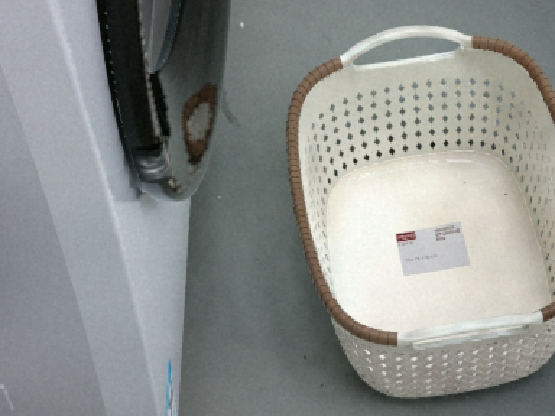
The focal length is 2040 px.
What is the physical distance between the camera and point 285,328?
5.878ft

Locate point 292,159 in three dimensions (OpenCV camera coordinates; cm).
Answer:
(1.3, -4.0, 170.0)

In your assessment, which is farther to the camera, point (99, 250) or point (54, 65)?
point (99, 250)

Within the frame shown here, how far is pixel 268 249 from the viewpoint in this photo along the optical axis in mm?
1838

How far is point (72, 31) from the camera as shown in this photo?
3.886ft

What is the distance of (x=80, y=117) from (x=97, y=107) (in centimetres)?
3.9

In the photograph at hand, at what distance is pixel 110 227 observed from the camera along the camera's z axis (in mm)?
1321

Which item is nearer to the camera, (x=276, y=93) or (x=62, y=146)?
(x=62, y=146)

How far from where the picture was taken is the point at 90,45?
4.059ft

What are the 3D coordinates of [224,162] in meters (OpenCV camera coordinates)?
(-0.049, -0.042, 1.892)

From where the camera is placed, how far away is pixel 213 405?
175.6 centimetres

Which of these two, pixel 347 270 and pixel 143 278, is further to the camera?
pixel 347 270

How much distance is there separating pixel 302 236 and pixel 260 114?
11.21 inches

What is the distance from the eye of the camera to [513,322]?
158.8cm

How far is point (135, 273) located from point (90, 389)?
0.150 metres

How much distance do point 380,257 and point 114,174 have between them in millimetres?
543

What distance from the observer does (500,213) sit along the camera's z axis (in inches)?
72.03

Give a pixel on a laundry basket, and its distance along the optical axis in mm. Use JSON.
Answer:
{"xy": [482, 285], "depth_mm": 1792}
